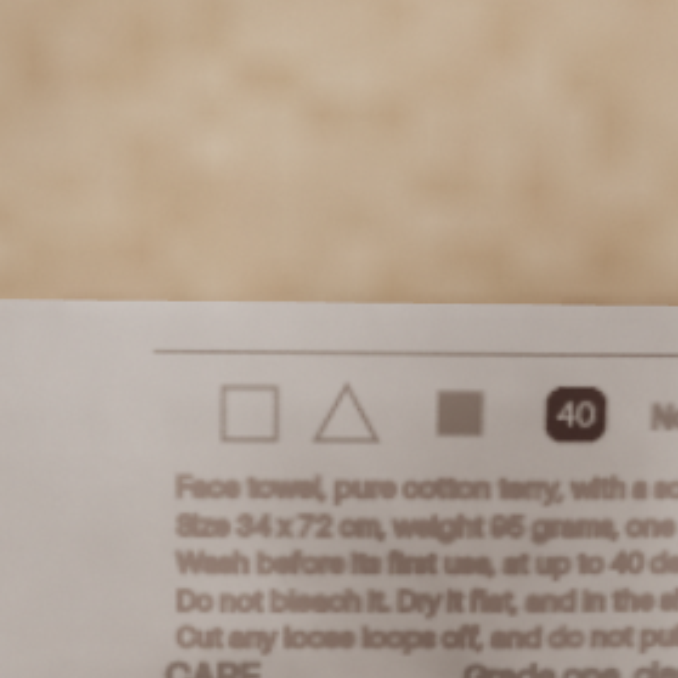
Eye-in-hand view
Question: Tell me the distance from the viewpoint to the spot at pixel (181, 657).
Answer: 12 cm.

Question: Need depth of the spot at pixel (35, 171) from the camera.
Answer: 12 cm.

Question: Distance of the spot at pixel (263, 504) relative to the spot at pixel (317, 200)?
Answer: 3 cm.

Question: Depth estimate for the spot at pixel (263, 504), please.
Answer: 12 cm.

